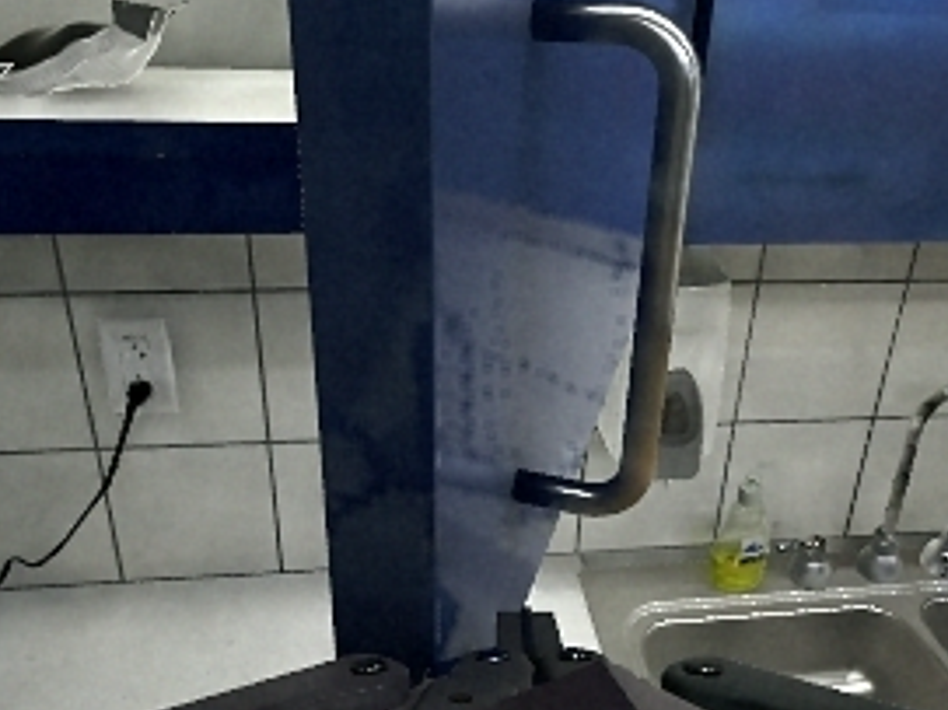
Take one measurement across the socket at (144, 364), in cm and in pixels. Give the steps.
True span ≈ 7.4 cm
Edge pixels: (105, 370), (171, 360)
Span in the image = √((171 - 105)² + (370 - 360)²) = 67 px
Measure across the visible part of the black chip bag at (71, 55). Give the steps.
True span ≈ 5.0 cm
Edge pixels: (61, 24), (83, 87)
Span in the image = √((83 - 61)² + (87 - 24)²) = 67 px
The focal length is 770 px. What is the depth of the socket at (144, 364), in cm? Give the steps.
Depth = focal length · true span / span in the image = 770 · 7.4 / 67 = 85.0 cm
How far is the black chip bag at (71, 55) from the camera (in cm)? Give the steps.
Depth = focal length · true span / span in the image = 770 · 5.0 / 67 = 57.5 cm
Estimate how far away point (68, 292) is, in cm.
85.1
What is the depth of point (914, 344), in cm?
102.1
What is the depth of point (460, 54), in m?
0.106
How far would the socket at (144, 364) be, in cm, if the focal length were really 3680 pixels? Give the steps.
Depth = focal length · true span / span in the image = 3680 · 7.4 / 67 = 406.4 cm
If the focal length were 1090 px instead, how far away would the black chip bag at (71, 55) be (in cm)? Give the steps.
Depth = focal length · true span / span in the image = 1090 · 5.0 / 67 = 81.3 cm
